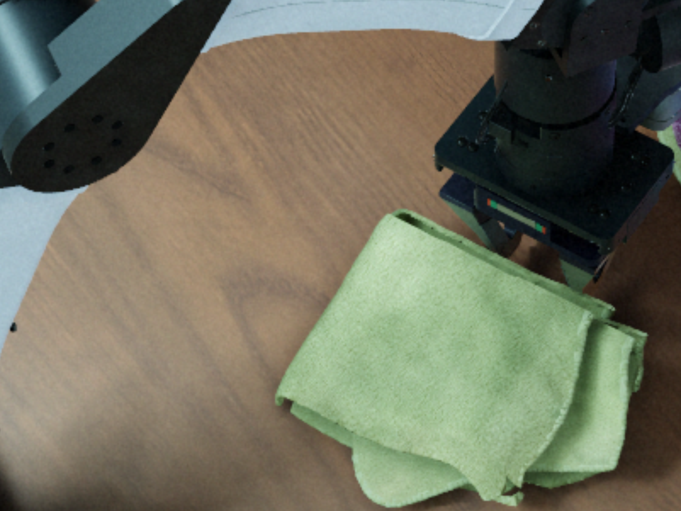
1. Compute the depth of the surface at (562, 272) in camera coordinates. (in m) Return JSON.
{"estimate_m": 1.66}
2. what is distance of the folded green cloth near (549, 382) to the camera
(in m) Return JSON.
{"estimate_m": 1.57}
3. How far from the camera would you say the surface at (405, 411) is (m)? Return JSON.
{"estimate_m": 1.60}
